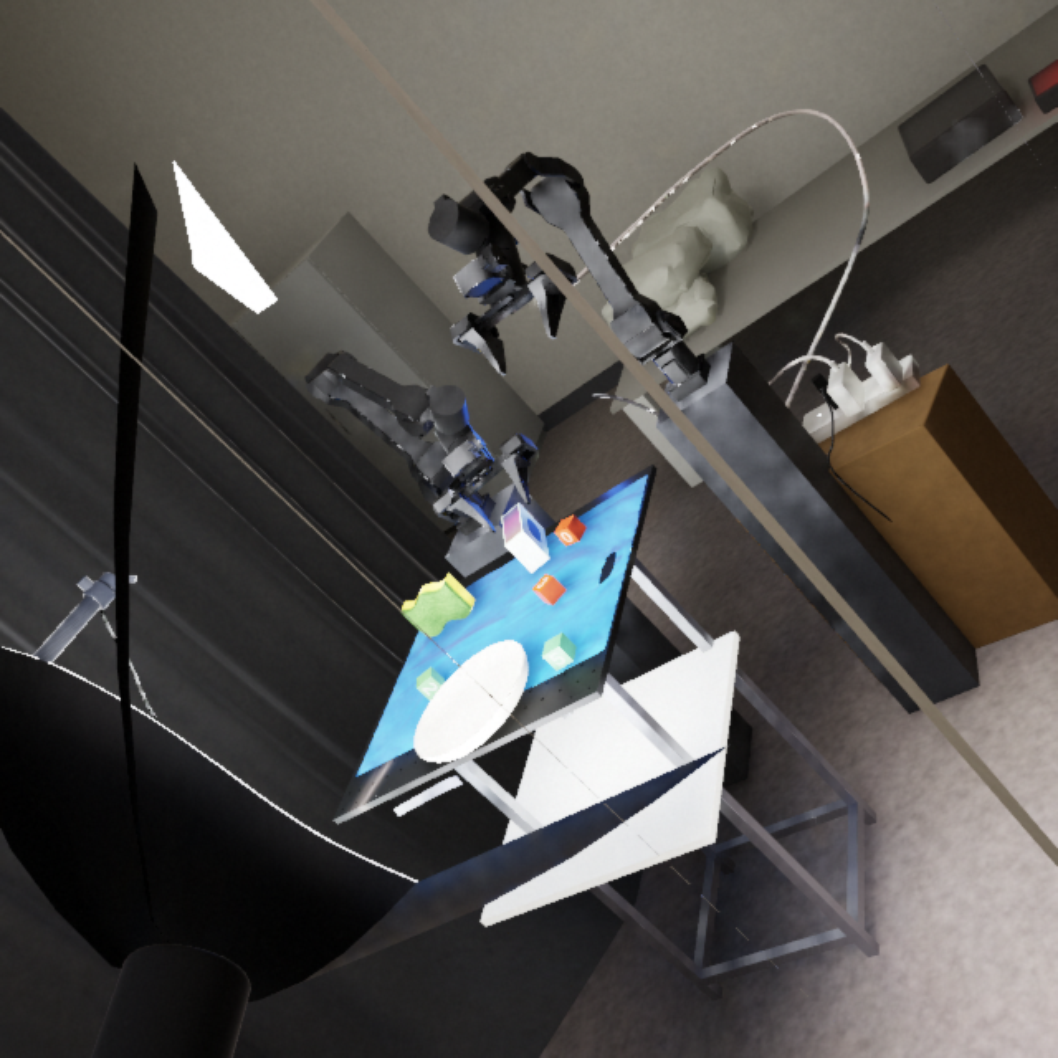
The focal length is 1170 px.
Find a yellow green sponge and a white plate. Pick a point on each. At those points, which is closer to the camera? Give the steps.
Yellow green sponge: pixel (442, 595), depth: about 184.1 cm
White plate: pixel (440, 729), depth: about 161.4 cm
Compare the depths: 161.4 < 184.1
Closer to the camera: white plate
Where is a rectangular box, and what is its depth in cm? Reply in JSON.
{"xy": [518, 521], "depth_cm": 181.7}
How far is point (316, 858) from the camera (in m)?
1.620
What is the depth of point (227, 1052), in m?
1.041
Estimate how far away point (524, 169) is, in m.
1.747
